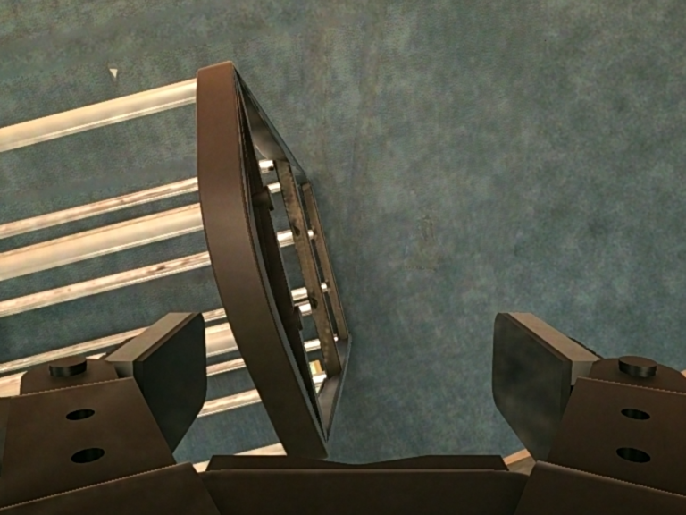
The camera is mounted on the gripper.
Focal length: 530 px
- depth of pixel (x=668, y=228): 589 millimeters.
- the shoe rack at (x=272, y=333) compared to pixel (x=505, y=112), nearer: The shoe rack at (x=272, y=333).
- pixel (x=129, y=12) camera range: 621 millimeters.
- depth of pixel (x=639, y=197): 592 millimeters.
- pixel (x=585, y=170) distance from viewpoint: 595 millimeters.
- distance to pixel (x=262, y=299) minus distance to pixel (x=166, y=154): -447 millimeters.
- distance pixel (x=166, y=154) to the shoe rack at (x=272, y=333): 499 millimeters.
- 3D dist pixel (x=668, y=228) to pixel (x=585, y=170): 111 millimeters.
